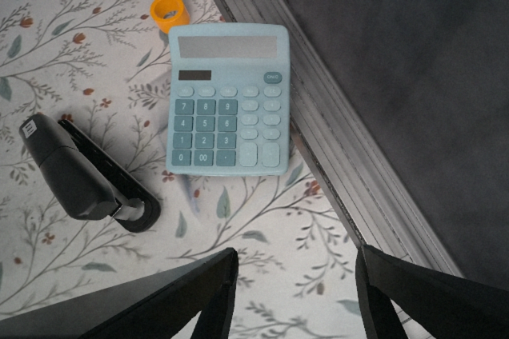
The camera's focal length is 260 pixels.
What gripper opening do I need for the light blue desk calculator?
12.0 centimetres
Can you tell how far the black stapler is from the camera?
18.8 centimetres
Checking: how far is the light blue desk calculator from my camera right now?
25.5 centimetres
